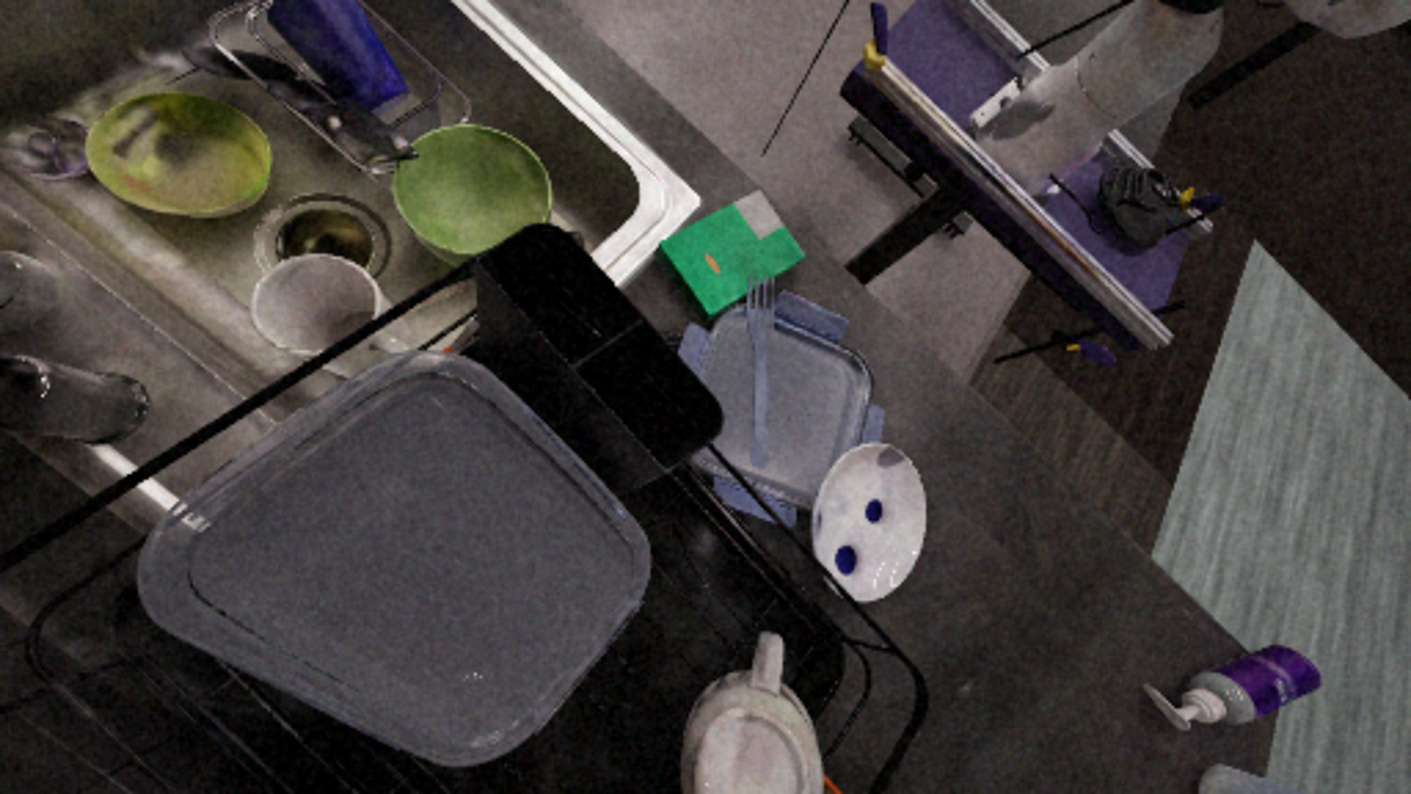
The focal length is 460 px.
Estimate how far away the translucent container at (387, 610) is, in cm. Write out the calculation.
Actual span ≈ 20.7 cm
Opposite edges: (263, 435), (547, 720)
Span in pixels = √((547 − 263)² + (720 − 435)²) = 402 px
Depth = focal length × actual span / span in pixels = 460 × 20.7 / 402 = 23.7 cm
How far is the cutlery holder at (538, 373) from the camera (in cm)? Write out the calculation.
Actual span ≈ 16.6 cm
Opposite edges: (487, 249), (679, 465)
Span in pixels = √((679 − 487)² + (465 − 249)²) = 289 px
Depth = focal length × actual span / span in pixels = 460 × 16.6 / 289 = 26.4 cm
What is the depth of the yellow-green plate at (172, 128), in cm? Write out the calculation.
Actual span ≈ 11.9 cm
Opposite edges: (171, 214), (186, 93)
Span in pixels = √((186 − 171)² + (214 − 93)²) = 122 px
Depth = focal length × actual span / span in pixels = 460 × 11.9 / 122 = 44.9 cm
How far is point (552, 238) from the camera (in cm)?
26.8
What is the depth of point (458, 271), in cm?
26.6
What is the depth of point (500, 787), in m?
0.312
